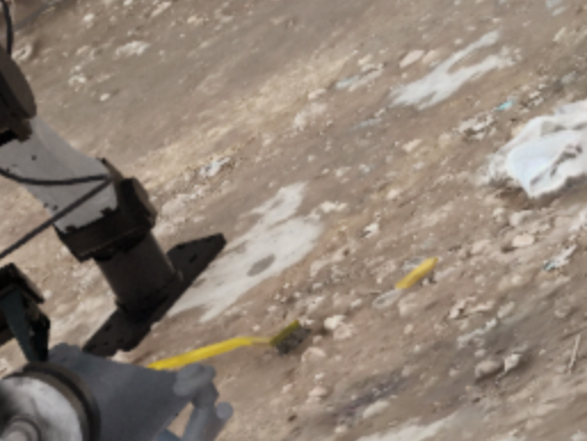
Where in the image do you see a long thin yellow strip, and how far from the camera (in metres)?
(291, 334), 4.839 metres

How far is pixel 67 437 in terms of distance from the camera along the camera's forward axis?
14.358 ft

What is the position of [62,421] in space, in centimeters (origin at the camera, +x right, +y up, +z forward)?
(-18.8, -16.4, 437.4)

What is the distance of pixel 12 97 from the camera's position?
4868 mm

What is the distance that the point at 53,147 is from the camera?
498.9cm

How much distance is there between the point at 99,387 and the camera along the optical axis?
4516 millimetres

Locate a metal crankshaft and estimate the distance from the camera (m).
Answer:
(23, 423), 4.371 m

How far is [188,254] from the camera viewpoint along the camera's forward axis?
522.6cm

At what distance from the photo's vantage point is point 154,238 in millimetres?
5156

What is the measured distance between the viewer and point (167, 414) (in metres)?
4.371

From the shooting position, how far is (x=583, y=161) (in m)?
4.874

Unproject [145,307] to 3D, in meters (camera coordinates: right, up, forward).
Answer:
(-0.142, -0.083, 5.149)

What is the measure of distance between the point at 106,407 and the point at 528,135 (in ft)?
2.180
